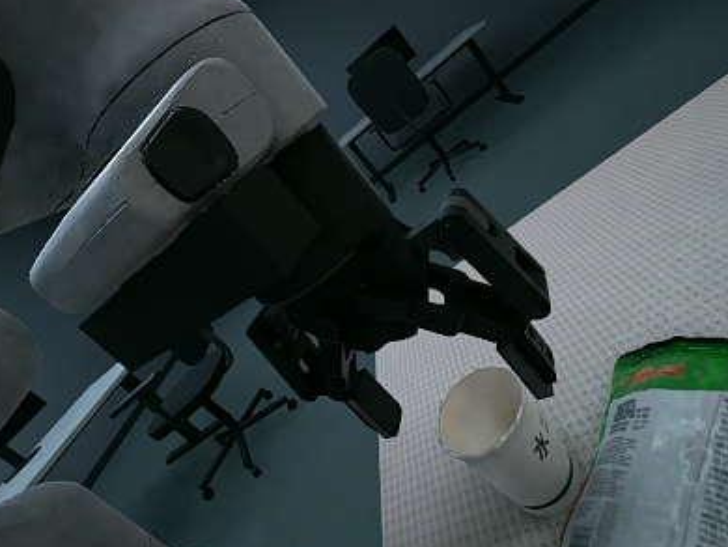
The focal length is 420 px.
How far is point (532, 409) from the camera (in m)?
0.280
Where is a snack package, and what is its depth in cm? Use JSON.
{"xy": [646, 525], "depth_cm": 21.9}
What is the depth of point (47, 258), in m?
0.118
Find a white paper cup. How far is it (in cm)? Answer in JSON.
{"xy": [529, 465], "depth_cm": 27.2}
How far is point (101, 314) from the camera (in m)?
0.142
